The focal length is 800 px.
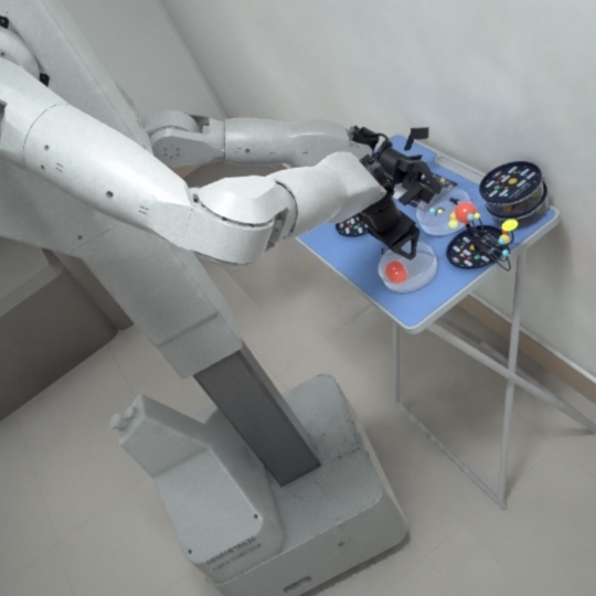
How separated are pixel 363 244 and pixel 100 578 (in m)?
1.396

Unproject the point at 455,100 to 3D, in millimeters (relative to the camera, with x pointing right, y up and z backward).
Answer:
(342, 428, -1727)

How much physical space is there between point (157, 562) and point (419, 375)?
97.4 centimetres

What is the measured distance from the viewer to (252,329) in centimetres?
297.6

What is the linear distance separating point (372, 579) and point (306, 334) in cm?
98.9

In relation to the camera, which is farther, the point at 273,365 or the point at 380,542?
the point at 273,365

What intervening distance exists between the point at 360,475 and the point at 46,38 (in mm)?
1252

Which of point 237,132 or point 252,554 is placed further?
point 252,554

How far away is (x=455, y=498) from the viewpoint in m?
2.115

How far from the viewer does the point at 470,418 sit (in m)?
2.272

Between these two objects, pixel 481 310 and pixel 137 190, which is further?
pixel 481 310

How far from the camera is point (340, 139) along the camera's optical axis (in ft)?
5.808

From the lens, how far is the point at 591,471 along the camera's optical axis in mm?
2002

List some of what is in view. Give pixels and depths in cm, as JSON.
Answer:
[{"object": "solar system model", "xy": [491, 243], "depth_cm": 160.7}]

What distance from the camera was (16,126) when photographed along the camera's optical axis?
43.57 inches

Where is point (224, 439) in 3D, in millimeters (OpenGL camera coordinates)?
(-187, -362, -2036)

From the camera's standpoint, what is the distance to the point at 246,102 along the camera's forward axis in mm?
3375

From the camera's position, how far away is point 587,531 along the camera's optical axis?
6.230 feet
